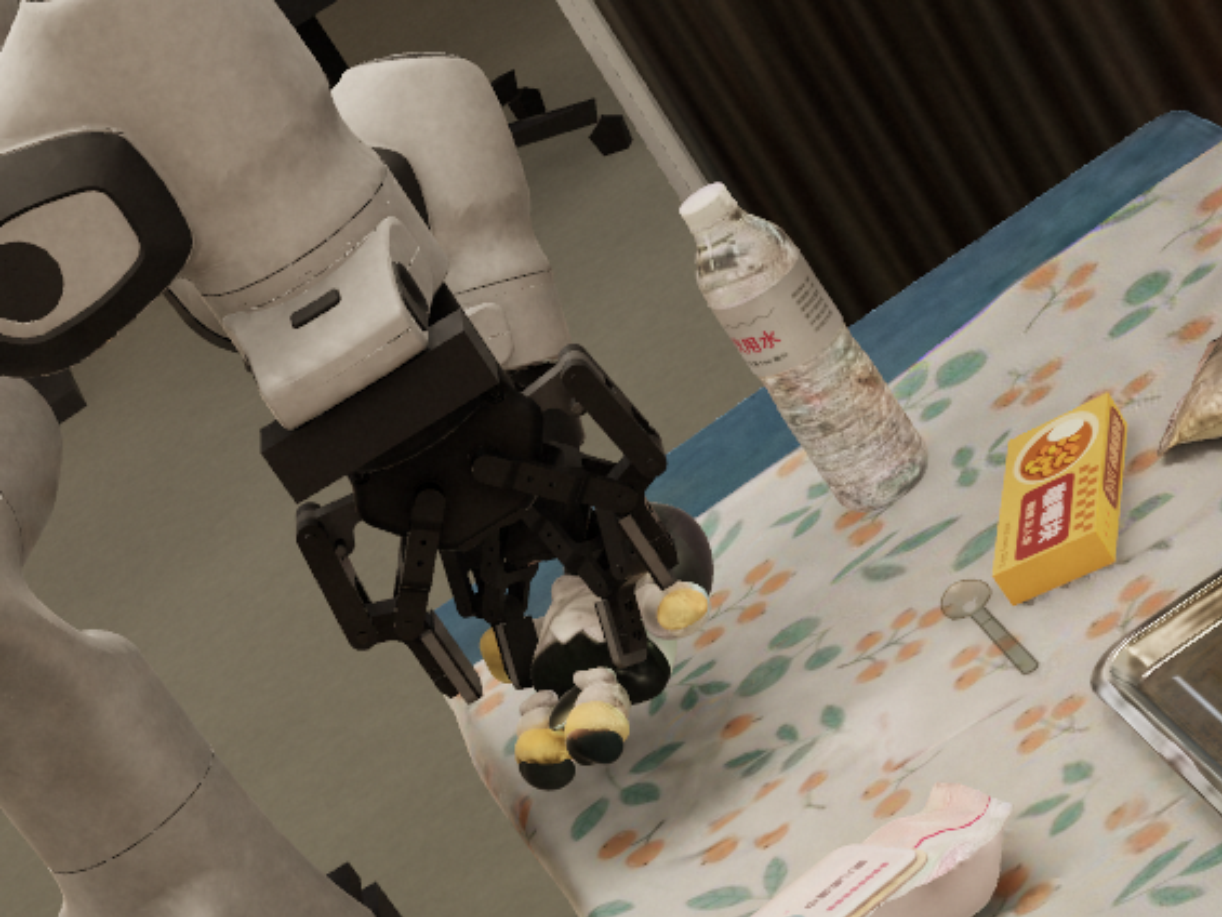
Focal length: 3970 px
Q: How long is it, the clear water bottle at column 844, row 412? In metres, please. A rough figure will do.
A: 0.2 m.
